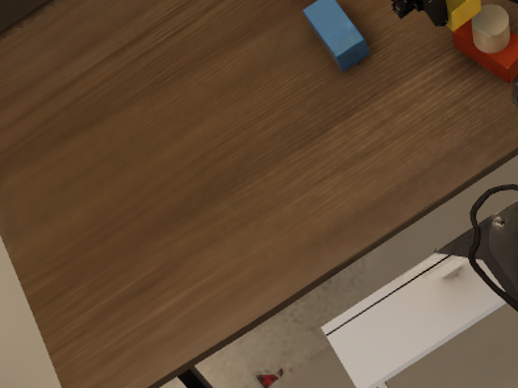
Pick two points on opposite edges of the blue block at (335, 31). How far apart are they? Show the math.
Physical size ≈ 6.7 cm
Endpoints: (315, 2), (357, 61)
Size in pixels = sqrt((357 - 315)^2 + (61 - 2)^2) = 72 px
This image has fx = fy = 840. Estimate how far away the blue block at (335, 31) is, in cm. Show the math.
Distance from the camera = focal length * physical size / size in pixels = 840 * 6.7 / 72 = 78.2 cm
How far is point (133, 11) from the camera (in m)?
0.856
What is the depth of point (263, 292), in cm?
70.0
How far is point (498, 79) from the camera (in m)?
0.721
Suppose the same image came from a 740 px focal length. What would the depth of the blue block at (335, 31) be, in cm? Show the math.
Distance from the camera = focal length * physical size / size in pixels = 740 * 6.7 / 72 = 68.9 cm
